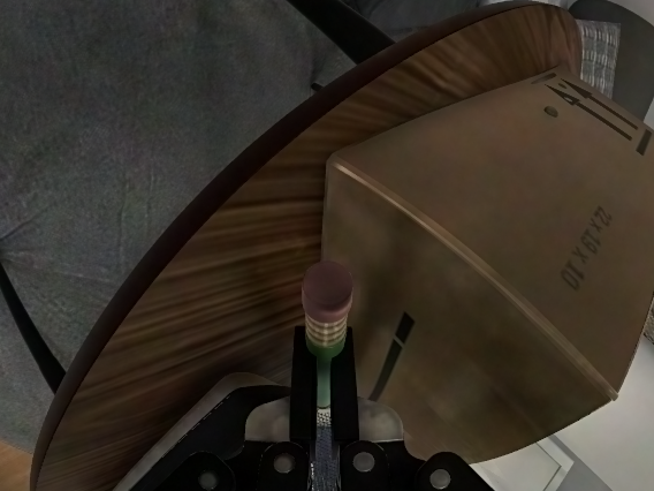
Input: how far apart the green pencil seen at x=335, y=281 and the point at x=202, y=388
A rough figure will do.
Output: 12cm
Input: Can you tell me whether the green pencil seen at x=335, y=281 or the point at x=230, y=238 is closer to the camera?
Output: the green pencil seen at x=335, y=281
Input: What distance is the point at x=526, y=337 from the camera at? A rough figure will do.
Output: 8cm
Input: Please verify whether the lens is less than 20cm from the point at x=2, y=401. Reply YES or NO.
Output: NO
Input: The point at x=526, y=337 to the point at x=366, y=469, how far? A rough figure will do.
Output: 5cm
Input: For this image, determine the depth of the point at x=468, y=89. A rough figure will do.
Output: 14cm
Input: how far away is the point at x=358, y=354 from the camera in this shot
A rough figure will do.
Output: 17cm
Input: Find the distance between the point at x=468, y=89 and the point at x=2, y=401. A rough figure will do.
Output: 99cm
